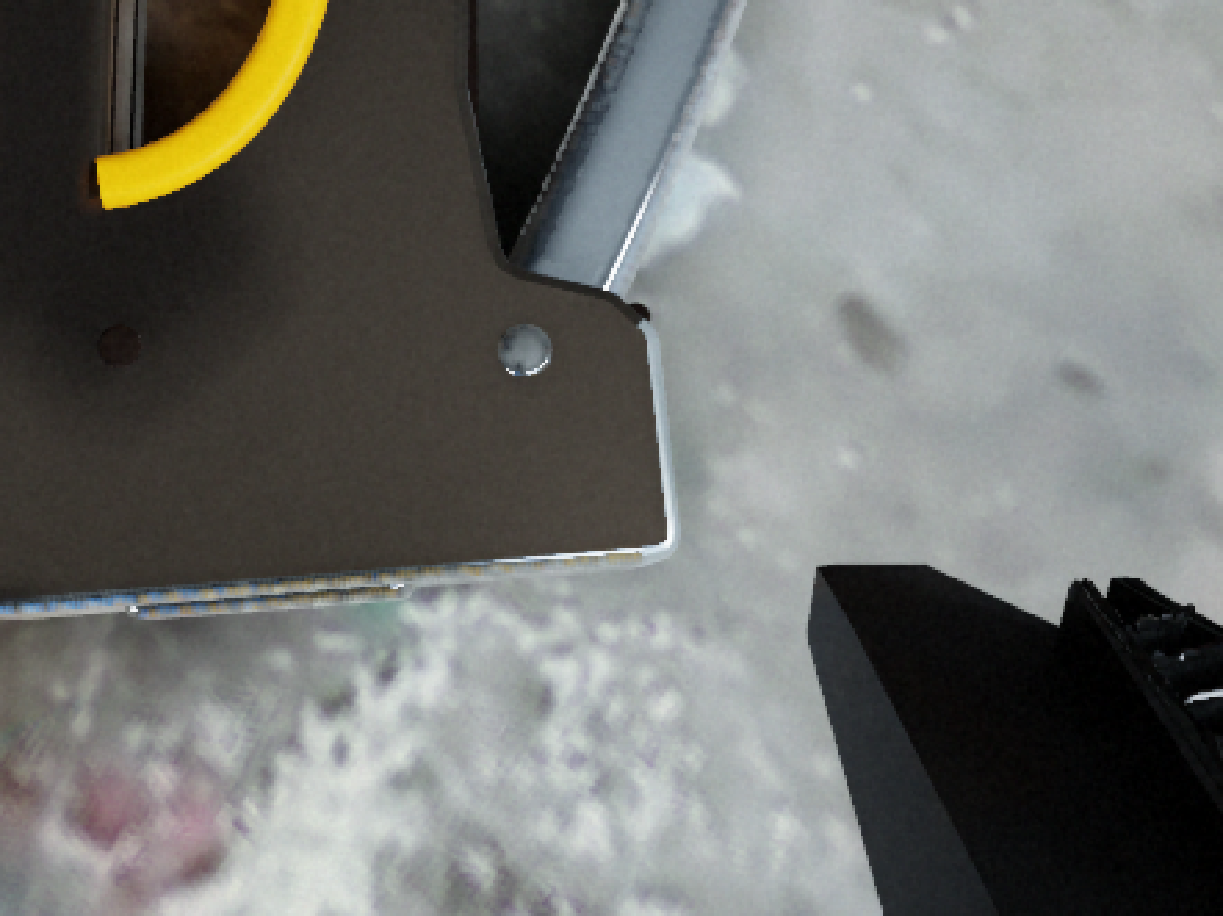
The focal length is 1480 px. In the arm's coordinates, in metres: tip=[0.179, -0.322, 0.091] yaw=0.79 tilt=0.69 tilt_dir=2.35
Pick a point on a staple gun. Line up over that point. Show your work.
Staple gun: at (485, 408)
Spot straight below the gripper: (345, 478)
Error right in the picture ≈ 0.016 m
Error up in the picture ≈ 0.008 m
Picture right, in the arm's axes = (cos(yaw), sin(yaw)) = (cos(0.79), sin(0.79)) = (0.704, 0.710)
Picture up, in the arm's axes = (-sin(yaw), cos(yaw)) = (-0.710, 0.704)
Move = error right × picture right + error up × picture up = 0.016 × (0.704, 0.710) + 0.008 × (-0.710, 0.704) = (0.006, 0.017) m
New position = tip + move = (0.179, -0.322) + (0.006, 0.017) = (0.185, -0.305) m
Distance to move = √(0.006² + 0.017²) = 0.018 m
Lined up before the move (within 0.02 m)? 0.018 < 0.02, so yes
